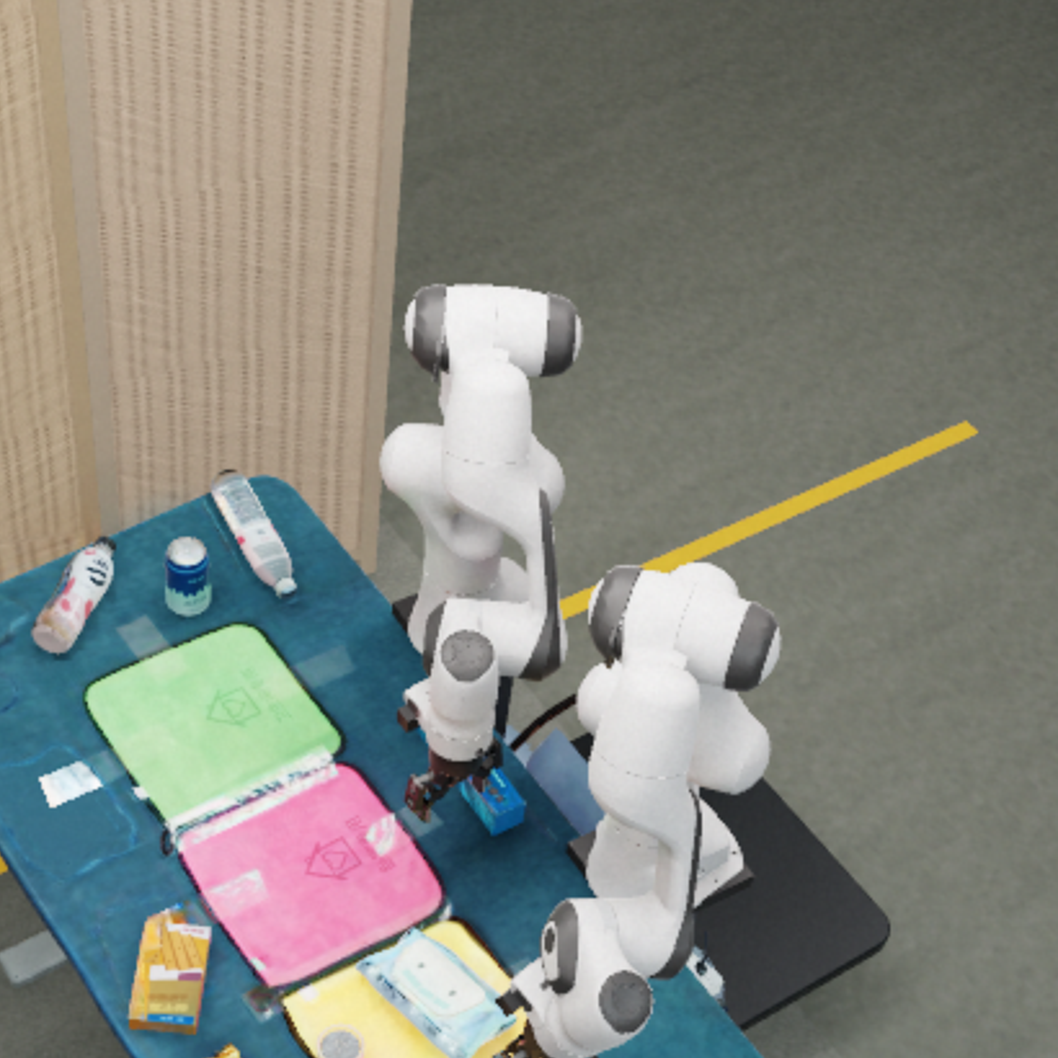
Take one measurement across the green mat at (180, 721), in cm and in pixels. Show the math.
True size: about 39.8 cm
Endpoints: (83, 689), (337, 774)
Size in pixels = sqrt((337 - 83)^2 + (774 - 689)^2) = 268 px
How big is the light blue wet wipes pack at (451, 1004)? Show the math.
True size: about 17.9 cm
Endpoints: (392, 949), (488, 1039)
Size in pixels = sqrt((488 - 392)^2 + (1039 - 949)^2) = 132 px
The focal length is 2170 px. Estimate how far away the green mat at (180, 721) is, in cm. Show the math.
Distance from the camera = focal length * true size / size in pixels = 2170 * 39.8 / 268 = 322.3 cm
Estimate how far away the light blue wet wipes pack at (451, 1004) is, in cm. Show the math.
Distance from the camera = focal length * true size / size in pixels = 2170 * 17.9 / 132 = 294.3 cm
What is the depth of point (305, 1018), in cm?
287.2
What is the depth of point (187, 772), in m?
3.10
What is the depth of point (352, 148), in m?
3.48
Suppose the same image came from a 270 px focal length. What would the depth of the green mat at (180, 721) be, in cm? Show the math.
Distance from the camera = focal length * true size / size in pixels = 270 * 39.8 / 268 = 40.1 cm
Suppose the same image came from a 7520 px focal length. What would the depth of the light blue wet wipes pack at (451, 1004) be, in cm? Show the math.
Distance from the camera = focal length * true size / size in pixels = 7520 * 17.9 / 132 = 1019.8 cm
